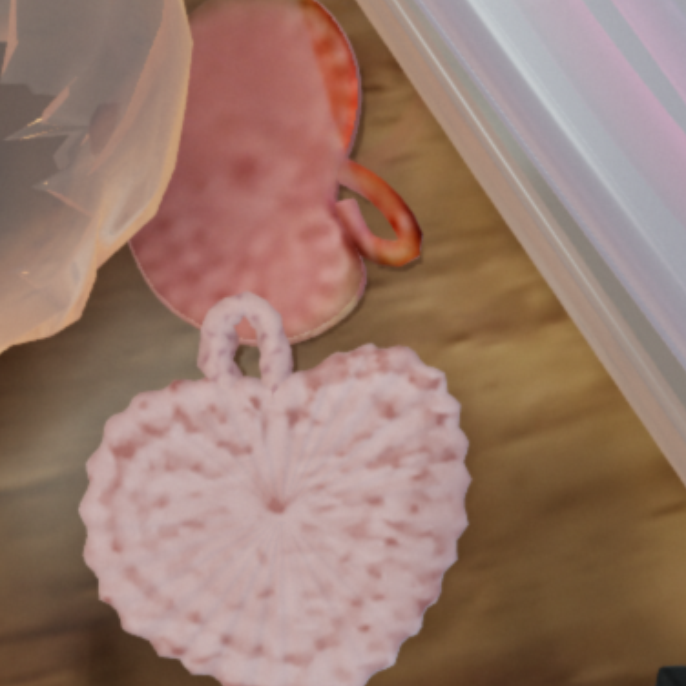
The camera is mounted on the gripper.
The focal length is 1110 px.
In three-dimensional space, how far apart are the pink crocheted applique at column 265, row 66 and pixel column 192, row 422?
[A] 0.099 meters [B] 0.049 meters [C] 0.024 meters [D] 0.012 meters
[B] 0.049 meters
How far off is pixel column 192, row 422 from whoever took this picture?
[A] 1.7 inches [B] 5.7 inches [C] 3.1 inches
[B] 5.7 inches
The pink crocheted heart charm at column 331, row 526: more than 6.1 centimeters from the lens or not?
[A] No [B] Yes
[B] Yes
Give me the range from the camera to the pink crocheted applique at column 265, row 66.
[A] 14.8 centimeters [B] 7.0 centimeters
[A] 14.8 centimeters
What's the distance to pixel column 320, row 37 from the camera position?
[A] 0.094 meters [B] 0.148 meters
[B] 0.148 meters
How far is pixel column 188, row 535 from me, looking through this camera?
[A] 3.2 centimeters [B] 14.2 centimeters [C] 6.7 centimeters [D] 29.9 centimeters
[B] 14.2 centimeters
